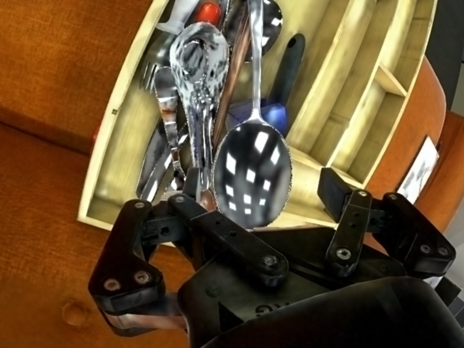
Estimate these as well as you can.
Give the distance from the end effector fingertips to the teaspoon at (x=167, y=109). 3.5 inches.
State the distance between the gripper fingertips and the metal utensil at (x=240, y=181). 0.9 inches.
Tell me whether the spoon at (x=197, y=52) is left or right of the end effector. Left.
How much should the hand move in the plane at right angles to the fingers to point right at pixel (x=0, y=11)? Left: 13.0 inches; up: 7.2 inches.
